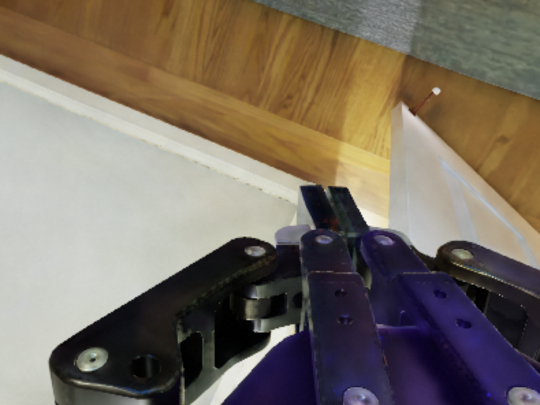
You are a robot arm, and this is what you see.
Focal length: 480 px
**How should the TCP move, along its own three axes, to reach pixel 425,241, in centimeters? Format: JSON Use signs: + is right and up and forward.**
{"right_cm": 18, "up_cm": -19, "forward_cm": 31}

